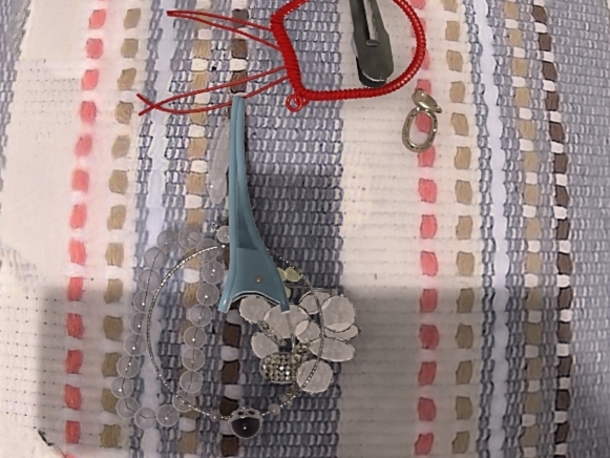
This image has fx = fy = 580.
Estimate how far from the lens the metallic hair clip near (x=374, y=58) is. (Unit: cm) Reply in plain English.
Along the camera's viewing axis, the metallic hair clip near (x=374, y=58) is 19.8 centimetres out.
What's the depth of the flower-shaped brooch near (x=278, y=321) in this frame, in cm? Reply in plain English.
Along the camera's viewing axis, the flower-shaped brooch near (x=278, y=321) is 19.1 centimetres out.
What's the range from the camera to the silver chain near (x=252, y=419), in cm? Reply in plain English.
Looking through the camera, the silver chain near (x=252, y=419) is about 17.8 centimetres away.
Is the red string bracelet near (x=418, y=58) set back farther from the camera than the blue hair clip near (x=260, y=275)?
Yes.
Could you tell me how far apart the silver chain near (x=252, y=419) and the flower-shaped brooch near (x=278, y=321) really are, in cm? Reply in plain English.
The silver chain near (x=252, y=419) and the flower-shaped brooch near (x=278, y=321) are 3.3 centimetres apart.
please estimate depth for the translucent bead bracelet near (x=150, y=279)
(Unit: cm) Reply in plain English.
The depth of the translucent bead bracelet near (x=150, y=279) is 18.8 centimetres.
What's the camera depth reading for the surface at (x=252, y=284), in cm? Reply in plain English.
The surface at (x=252, y=284) lies at roughly 17.8 centimetres from the camera.
